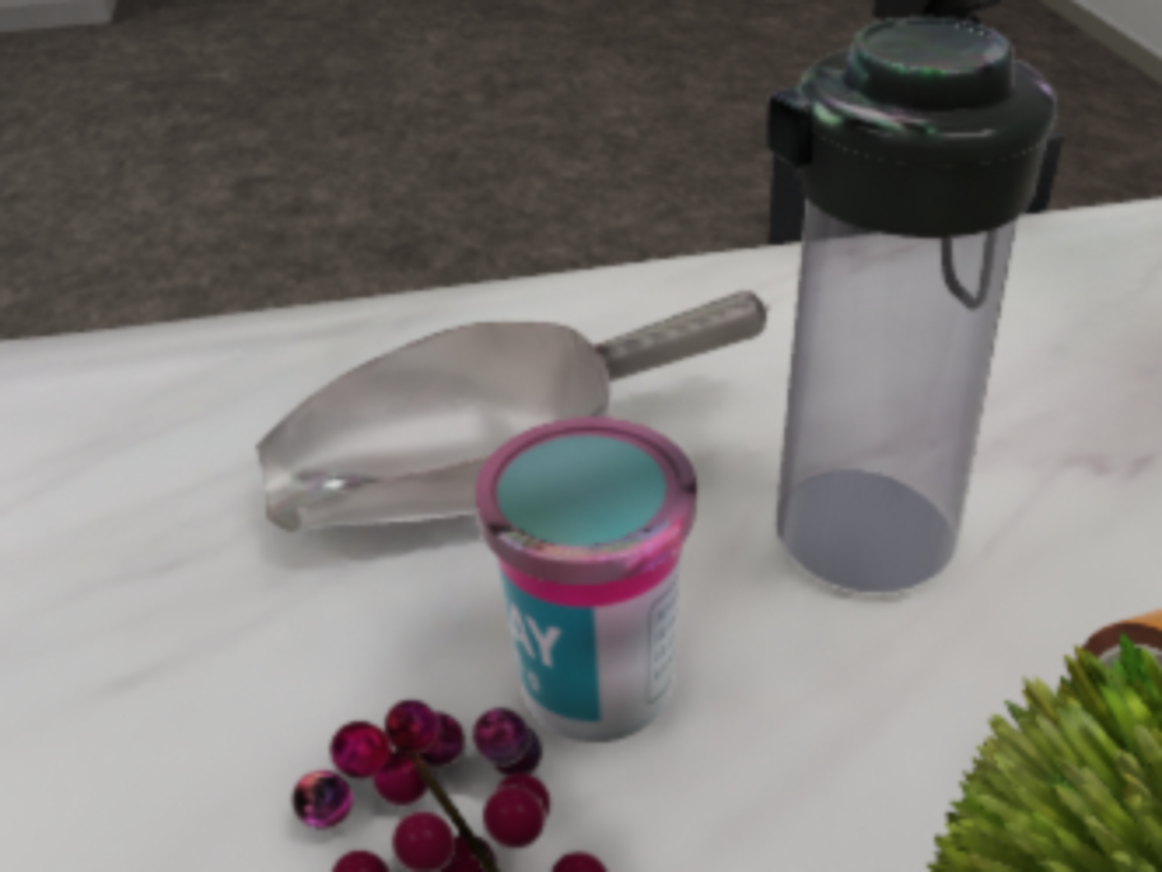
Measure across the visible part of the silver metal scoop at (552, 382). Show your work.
True size ≈ 23.2 cm
Edges: (266, 497), (758, 300)
Size in pixels = sqrt((758 - 266)^2 + (497 - 300)^2) = 530 px
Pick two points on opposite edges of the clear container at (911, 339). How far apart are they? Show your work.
True size ≈ 21.0 cm
Edges: (911, 18), (911, 587)
Size in pixels = 587 - 18 = 569 px
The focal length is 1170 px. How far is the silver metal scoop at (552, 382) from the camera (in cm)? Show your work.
Distance from the camera = focal length * true size / size in pixels = 1170 * 23.2 / 530 = 51.2 cm
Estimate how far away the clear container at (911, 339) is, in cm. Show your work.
Distance from the camera = focal length * true size / size in pixels = 1170 * 21.0 / 569 = 43.2 cm
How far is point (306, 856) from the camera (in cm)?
38.5
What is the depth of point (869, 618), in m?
0.463
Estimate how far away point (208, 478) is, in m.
0.532
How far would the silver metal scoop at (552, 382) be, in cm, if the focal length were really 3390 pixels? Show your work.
Distance from the camera = focal length * true size / size in pixels = 3390 * 23.2 / 530 = 148.4 cm
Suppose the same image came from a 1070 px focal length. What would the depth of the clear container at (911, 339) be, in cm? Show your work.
Distance from the camera = focal length * true size / size in pixels = 1070 * 21.0 / 569 = 39.5 cm
